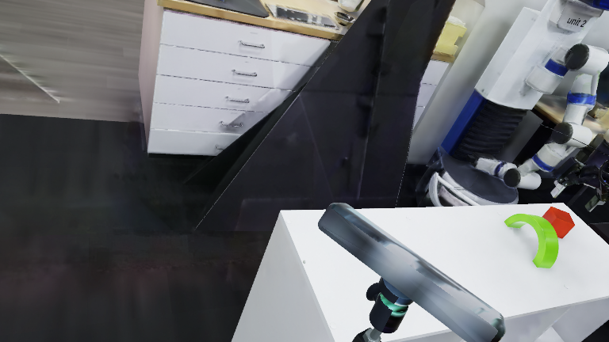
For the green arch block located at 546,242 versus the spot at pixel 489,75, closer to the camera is the green arch block located at 546,242.
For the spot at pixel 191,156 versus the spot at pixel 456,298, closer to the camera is the spot at pixel 456,298.
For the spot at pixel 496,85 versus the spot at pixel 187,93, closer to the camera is the spot at pixel 187,93.
